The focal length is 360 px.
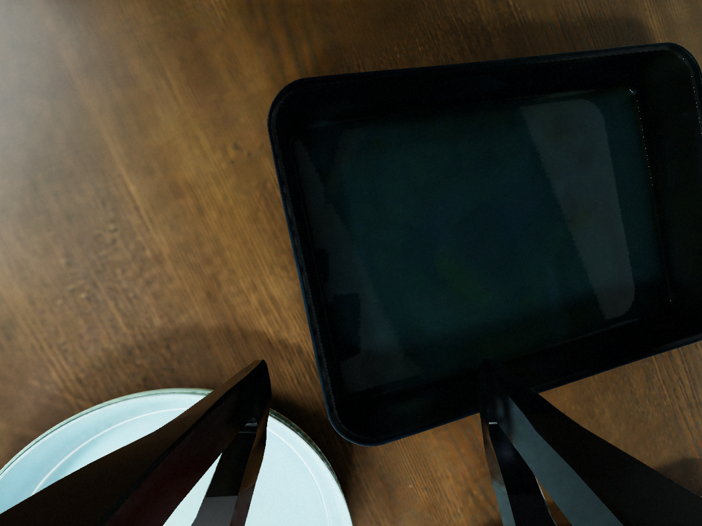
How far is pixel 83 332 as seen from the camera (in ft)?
0.671

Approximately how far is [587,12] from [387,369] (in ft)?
0.948

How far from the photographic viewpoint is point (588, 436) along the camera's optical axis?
0.059 m

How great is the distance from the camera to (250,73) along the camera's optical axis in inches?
8.55

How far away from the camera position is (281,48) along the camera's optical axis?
0.220 metres

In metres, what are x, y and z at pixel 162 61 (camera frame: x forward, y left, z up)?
(0.211, 0.104, 0.113)

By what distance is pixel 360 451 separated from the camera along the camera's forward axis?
22.4cm

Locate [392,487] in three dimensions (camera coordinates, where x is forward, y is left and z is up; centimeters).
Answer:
(22.6, -2.7, -14.2)

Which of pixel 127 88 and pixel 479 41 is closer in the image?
pixel 127 88

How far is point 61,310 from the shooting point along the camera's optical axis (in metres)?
0.203

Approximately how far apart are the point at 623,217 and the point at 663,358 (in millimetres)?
114

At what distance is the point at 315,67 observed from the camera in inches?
8.75

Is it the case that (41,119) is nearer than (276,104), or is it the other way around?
(276,104)

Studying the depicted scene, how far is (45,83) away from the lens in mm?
203

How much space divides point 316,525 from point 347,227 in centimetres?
17.0

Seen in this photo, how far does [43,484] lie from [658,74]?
43.0cm

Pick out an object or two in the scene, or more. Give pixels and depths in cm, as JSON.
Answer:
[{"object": "black tray", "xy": [438, 209], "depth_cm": 22.2}]
